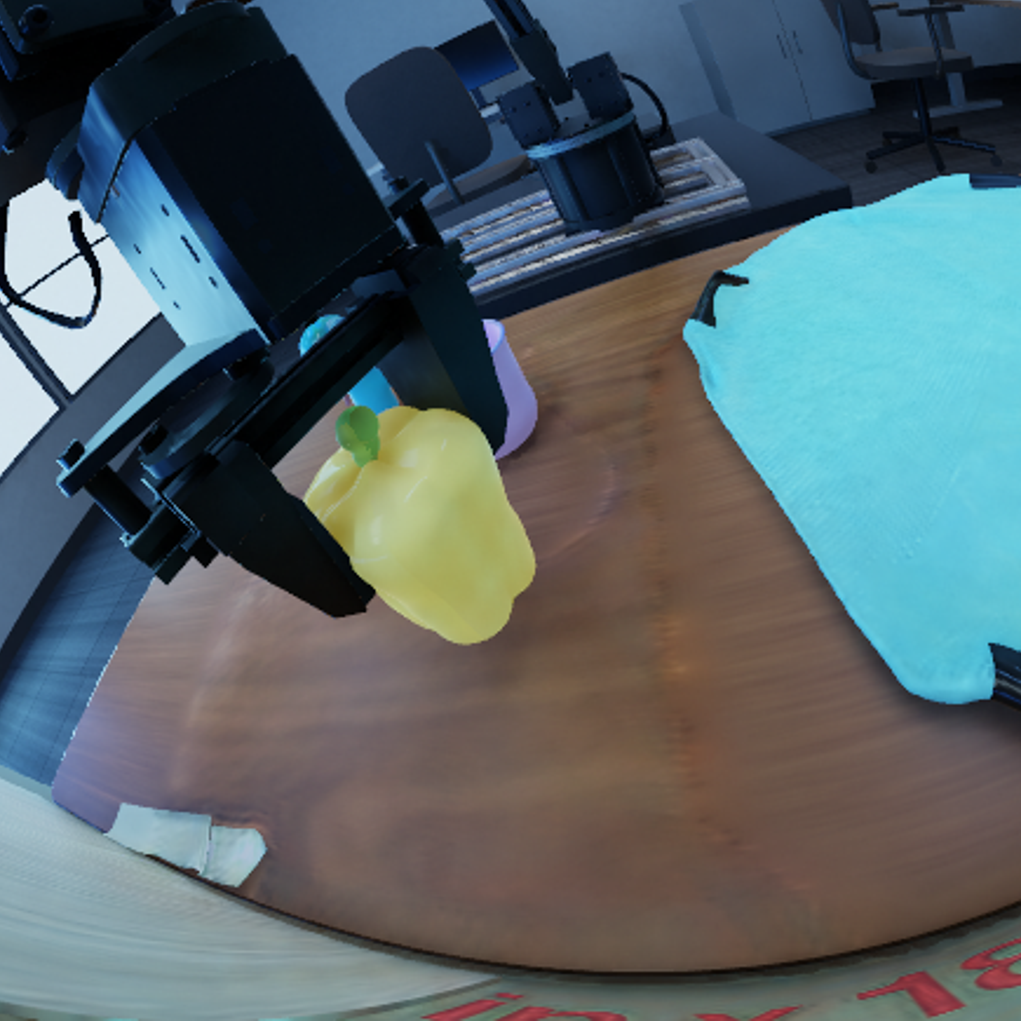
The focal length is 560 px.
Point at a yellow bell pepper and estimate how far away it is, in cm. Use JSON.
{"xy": [426, 519], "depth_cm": 10.9}
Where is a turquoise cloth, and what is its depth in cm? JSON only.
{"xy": [970, 402], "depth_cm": 14.2}
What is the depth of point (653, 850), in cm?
10.4
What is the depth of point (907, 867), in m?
0.072
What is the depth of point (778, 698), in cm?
11.8
